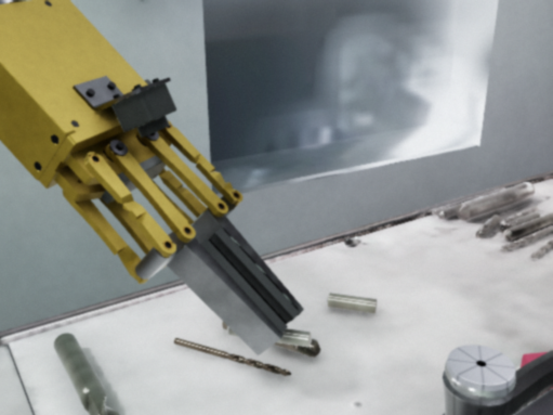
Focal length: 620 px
Is the collet at x=483, y=386 farther from the camera than the grey metal rod at x=531, y=236, or is it the other way around?
=> grey metal rod
Along the optical axis, what's the offset from pixel x=15, y=131 to the short steel rod at x=353, y=301 in millimetres? Just the number.
=> 116
What's the depth of pixel x=15, y=144 in this frame in millimetres? Just the number.
=> 333
What is the depth value of pixel x=188, y=243 in millimetres? Just the number.
=> 336
Please tell me the depth of pixel x=63, y=1 as seen from the camera. I need it in millimetres. Just the number.
=> 378
